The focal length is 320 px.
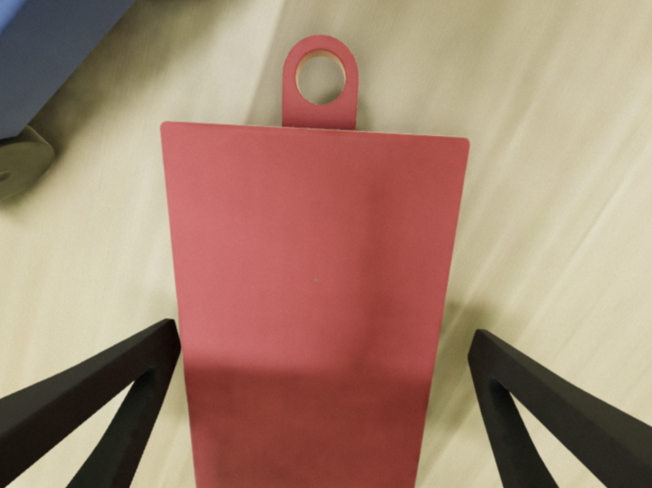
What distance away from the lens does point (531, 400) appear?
76mm

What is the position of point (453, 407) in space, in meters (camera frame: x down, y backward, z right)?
(0.077, -0.150, 0.061)

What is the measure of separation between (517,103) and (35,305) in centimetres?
20.7

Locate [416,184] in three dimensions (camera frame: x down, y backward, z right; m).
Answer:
(-0.014, -0.075, 0.022)

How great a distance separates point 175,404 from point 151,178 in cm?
10.5

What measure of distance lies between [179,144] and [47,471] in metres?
0.197

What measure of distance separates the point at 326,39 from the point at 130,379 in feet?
0.326

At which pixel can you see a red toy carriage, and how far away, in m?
[275,375], 0.093 m

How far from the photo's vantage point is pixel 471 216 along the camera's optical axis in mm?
122

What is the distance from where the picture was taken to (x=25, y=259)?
0.134 metres

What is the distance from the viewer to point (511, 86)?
0.354ft

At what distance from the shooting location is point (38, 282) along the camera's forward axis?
0.448 feet

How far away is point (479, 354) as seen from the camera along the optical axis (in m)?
0.102

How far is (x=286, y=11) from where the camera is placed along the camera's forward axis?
10.4 cm

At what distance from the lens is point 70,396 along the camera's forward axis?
6.7 cm

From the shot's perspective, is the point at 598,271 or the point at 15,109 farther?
the point at 598,271

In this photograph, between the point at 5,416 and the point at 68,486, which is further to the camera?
the point at 68,486

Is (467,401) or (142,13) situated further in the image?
(467,401)
